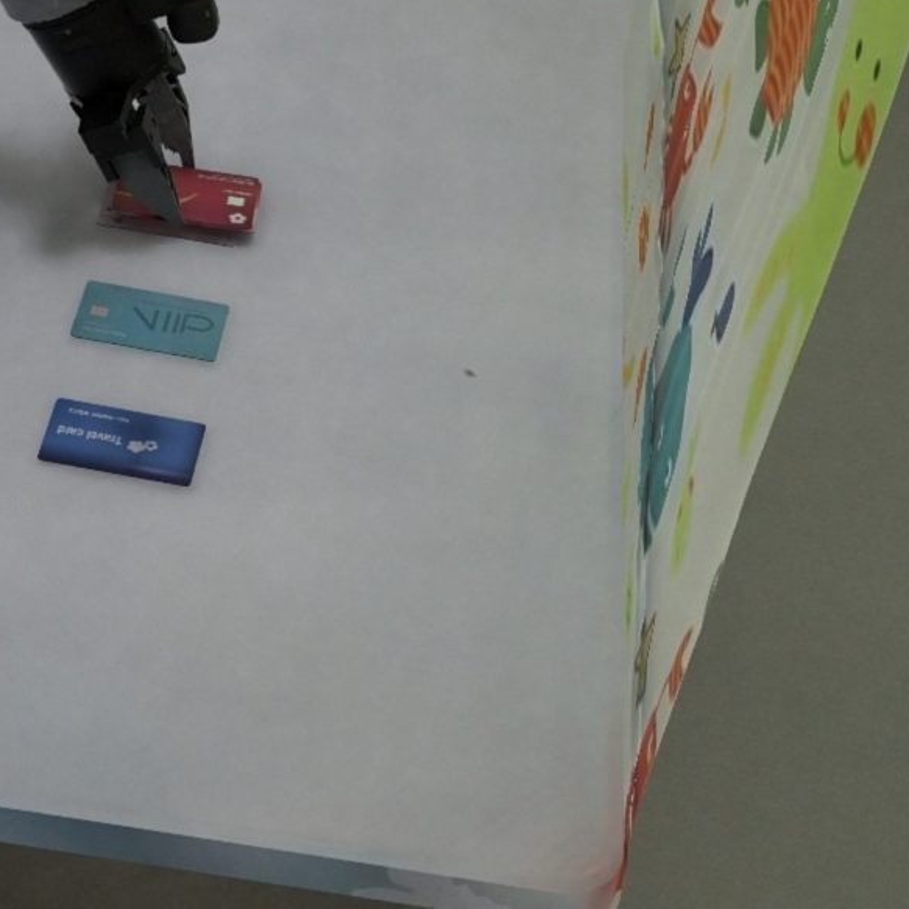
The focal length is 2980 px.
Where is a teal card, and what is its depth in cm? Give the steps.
Location: (166, 331)
Edge pixels: (78, 307), (222, 333)
Apparent size = √((222 − 78)² + (333 − 307)²) = 146 px
True size ≈ 8.6 cm
Distance from the camera = focal length × true size ÷ apparent size = 2980 × 8.6 ÷ 146 = 175.5 cm
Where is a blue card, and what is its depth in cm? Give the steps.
Location: (81, 437)
Edge pixels: (46, 428), (197, 455)
Apparent size = √((197 − 46)² + (455 − 428)²) = 153 px
True size ≈ 8.5 cm
Distance from the camera = focal length × true size ÷ apparent size = 2980 × 8.5 ÷ 153 = 165.6 cm
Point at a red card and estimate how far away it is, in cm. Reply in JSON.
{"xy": [208, 206], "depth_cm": 181.5}
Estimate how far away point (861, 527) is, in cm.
283.9
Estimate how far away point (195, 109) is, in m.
1.920
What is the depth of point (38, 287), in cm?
175.3
